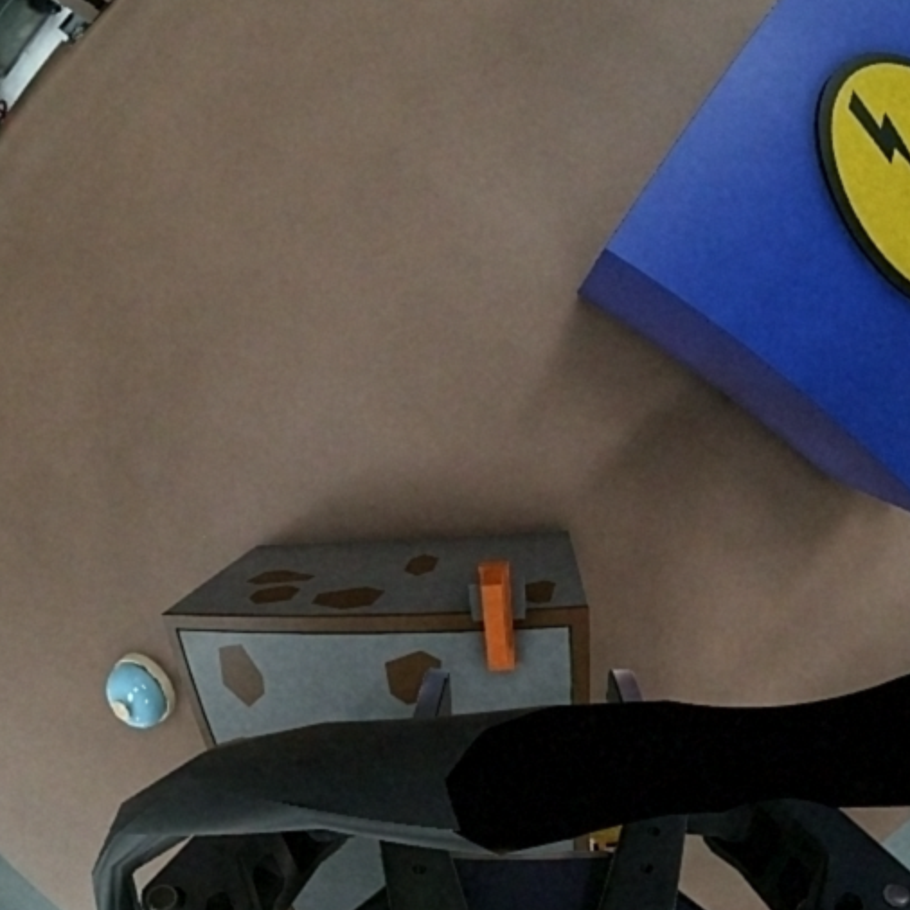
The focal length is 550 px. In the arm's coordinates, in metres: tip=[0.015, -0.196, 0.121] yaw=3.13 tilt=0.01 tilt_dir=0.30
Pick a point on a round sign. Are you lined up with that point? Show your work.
Round sign: at (900, 186)
Spot straight below the gripper: (525, 517)
Error right in the image ~ 0.174 m
Error up in the image ~ 0.191 m
Image right, in the arm's axes = (cos(yaw), sin(yaw)) = (cos(3.13), sin(3.13)) = (-1.000, 0.012)
Image up, in the arm's axes = (-sin(yaw), cos(yaw)) = (-0.012, -1.000)
Move = error right * image right + error up * image up = 0.174 * (-1.000, 0.012) + 0.191 * (-0.012, -1.000) = (-0.176, -0.189) m
New position = tip + move = (0.015, -0.196) + (-0.176, -0.189) = (-0.161, -0.385) m
Distance to move = sqrt((-0.176)**2 + (-0.189)**2) = 0.258 m
Lined up (within 0.02 m)? 0.258 >= 0.02, so no
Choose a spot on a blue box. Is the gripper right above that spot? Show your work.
Blue box: at (734, 222)
Spot straight below the gripper: (525, 517)
Error right in the image ~ 0.086 m
Error up in the image ~ 0.159 m
Image right, in the arm's axes = (cos(yaw), sin(yaw)) = (cos(3.13), sin(3.13)) = (-1.000, 0.012)
Image up, in the arm's axes = (-sin(yaw), cos(yaw)) = (-0.012, -1.000)
Move = error right * image right + error up * image up = 0.086 * (-1.000, 0.012) + 0.159 * (-0.012, -1.000) = (-0.088, -0.158) m
New position = tip + move = (0.015, -0.196) + (-0.088, -0.158) = (-0.073, -0.354) m
Distance to move = sqrt((-0.088)**2 + (-0.158)**2) = 0.181 m
Lined up (within 0.02 m)? 0.181 >= 0.02, so no
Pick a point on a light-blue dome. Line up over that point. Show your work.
Light-blue dome: at (144, 687)
Spot straight below the gripper: (525, 517)
Error right in the image ~ -0.317 m
Error up in the image ~ -0.141 m
Image right, in the arm's axes = (cos(yaw), sin(yaw)) = (cos(3.13), sin(3.13)) = (-1.000, 0.012)
Image up, in the arm's axes = (-sin(yaw), cos(yaw)) = (-0.012, -1.000)
Move = error right * image right + error up * image up = -0.317 * (-1.000, 0.012) + (-0.141) * (-0.012, -1.000) = (0.319, 0.137) m
New position = tip + move = (0.015, -0.196) + (0.319, 0.137) = (0.334, -0.059) m
Distance to move = sqrt(0.319**2 + 0.137**2) = 0.347 m
Lined up already (within 0.02 m)? 0.347 >= 0.02, so no
